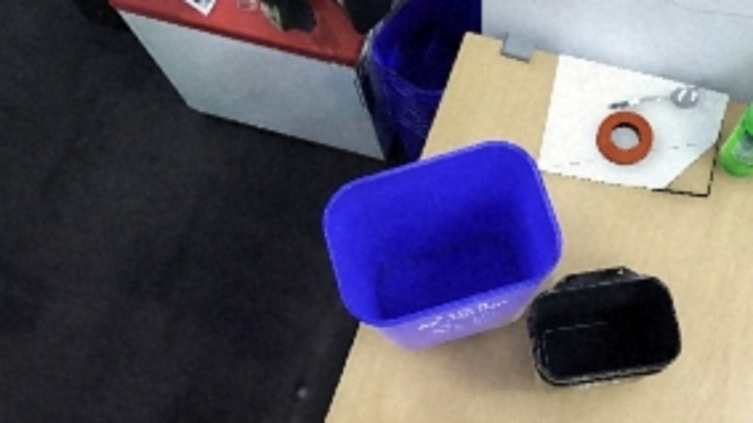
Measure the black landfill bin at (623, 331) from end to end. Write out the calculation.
Physical size ≈ 19.5 cm
Opposite edges: (532, 333), (675, 312)
Size in the image = sqrt((675 - 532)^2 + (333 - 312)^2) = 145 px
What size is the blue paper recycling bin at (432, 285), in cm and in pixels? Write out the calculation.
Physical size ≈ 29.0 cm
Opposite edges: (338, 279), (556, 215)
Size in the image = sqrt((556 - 338)^2 + (279 - 215)^2) = 227 px
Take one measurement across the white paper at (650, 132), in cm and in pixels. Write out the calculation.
Physical size ≈ 27.7 cm
Opposite edges: (548, 112), (712, 145)
Size in the image = sqrt((712 - 548)^2 + (145 - 112)^2) = 167 px
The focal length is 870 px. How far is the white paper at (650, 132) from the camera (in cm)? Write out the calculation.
Depth = focal length * physical size / size in the image = 870 * 27.7 / 167 = 144.3 cm
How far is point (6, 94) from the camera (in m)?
2.42
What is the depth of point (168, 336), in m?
2.18
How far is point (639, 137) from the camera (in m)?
1.44
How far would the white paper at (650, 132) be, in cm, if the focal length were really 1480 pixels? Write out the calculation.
Depth = focal length * physical size / size in the image = 1480 * 27.7 / 167 = 245.5 cm
